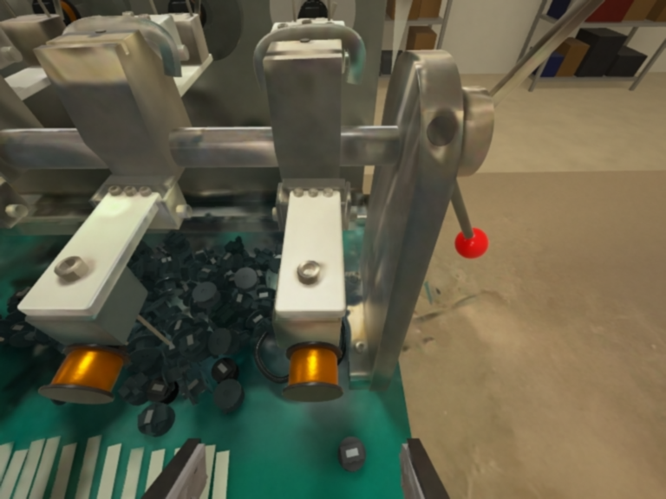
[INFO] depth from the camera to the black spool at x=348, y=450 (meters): 0.287
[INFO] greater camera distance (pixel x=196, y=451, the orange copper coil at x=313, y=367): orange copper coil at x=313, y=367
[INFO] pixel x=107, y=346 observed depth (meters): 0.135
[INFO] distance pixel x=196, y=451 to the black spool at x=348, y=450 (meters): 0.246
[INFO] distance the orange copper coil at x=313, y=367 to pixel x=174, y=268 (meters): 0.370
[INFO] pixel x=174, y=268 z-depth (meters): 0.420
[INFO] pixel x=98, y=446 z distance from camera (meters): 0.307
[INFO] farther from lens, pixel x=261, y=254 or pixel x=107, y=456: pixel x=261, y=254
